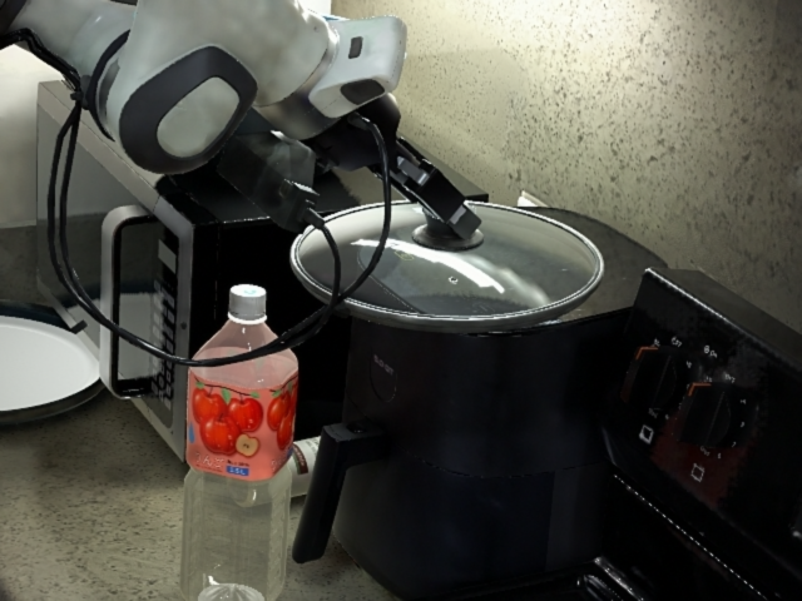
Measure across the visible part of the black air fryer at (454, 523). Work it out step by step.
Real size: about 22.2 cm
Endpoints: (312, 472), (546, 557)
Size in the image = sqrt((546 - 312)^2 + (557 - 472)^2) = 249 px
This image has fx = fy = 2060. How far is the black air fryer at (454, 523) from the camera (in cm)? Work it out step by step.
Distance = focal length * real size / size in the image = 2060 * 22.2 / 249 = 183.7 cm
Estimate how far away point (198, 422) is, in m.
1.76
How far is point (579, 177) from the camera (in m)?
2.04
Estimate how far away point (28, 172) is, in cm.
240.6
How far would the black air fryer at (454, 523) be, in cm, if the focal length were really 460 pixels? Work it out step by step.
Distance = focal length * real size / size in the image = 460 * 22.2 / 249 = 41.0 cm
